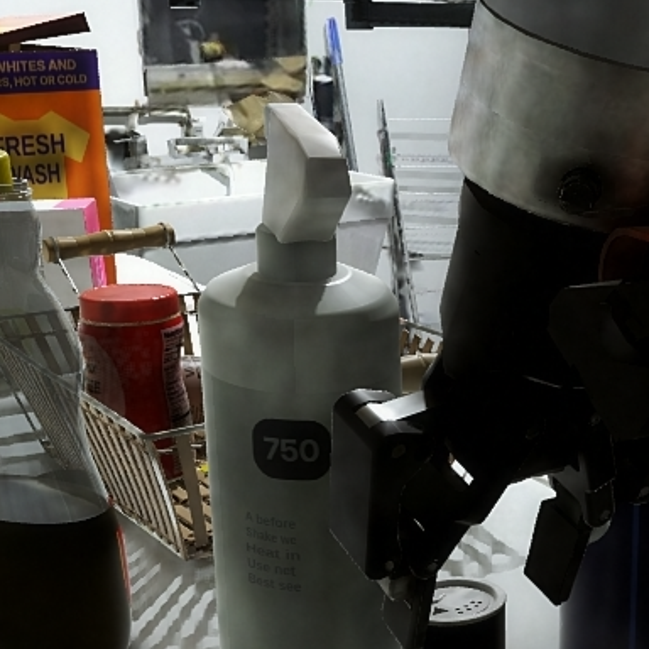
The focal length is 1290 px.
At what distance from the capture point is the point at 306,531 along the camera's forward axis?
509mm

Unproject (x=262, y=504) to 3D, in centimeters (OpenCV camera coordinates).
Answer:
(-2.4, 7.1, 51.1)

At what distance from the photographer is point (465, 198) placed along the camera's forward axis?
385 millimetres

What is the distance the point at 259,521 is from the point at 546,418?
14.6 cm

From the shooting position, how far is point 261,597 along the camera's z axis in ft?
1.711

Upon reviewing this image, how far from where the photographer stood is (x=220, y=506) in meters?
0.529

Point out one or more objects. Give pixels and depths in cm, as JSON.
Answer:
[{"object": "clear bottle", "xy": [61, 589], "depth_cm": 61.3}]

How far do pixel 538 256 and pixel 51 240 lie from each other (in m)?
0.710

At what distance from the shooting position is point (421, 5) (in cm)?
145.6

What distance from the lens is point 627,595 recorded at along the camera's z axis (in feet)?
1.815

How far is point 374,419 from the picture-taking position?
1.277ft

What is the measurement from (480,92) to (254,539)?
0.754 feet

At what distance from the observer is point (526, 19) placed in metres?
0.338

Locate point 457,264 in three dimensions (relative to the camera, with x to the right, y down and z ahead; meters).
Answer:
(0.040, -0.018, 0.393)
